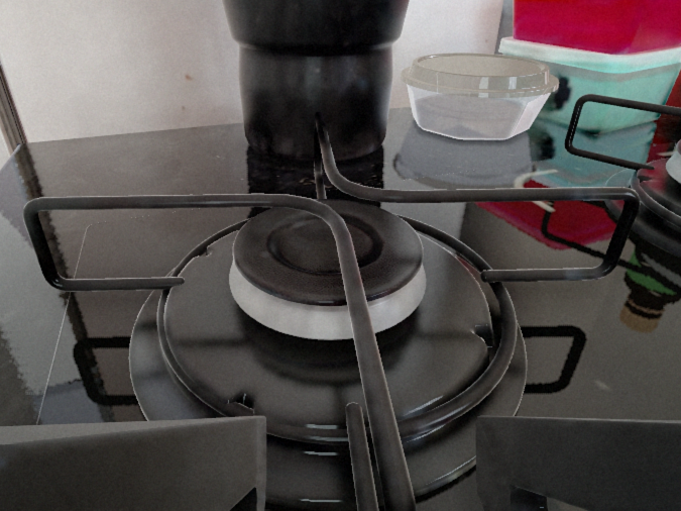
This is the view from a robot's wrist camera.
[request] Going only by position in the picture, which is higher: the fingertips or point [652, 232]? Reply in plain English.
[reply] Point [652, 232] is higher in the picture.
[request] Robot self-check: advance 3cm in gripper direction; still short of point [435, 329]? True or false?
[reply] True
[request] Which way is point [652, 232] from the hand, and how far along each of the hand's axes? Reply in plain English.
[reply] Move the gripper 15.8cm right, 4.2cm up and 13.6cm forward.
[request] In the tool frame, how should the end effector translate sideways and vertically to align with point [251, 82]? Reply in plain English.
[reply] To center point [251, 82] on the tool axis, the gripper moves 5.2cm left and 14.7cm up.
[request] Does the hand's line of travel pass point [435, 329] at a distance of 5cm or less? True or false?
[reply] True
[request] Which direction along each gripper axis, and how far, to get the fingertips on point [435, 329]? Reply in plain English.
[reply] Measured from the fingertips in the tool frame, point [435, 329] lies 3.0cm right, 1.0cm up and 6.1cm forward.
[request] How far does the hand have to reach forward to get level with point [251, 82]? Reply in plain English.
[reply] Still 22.4cm.
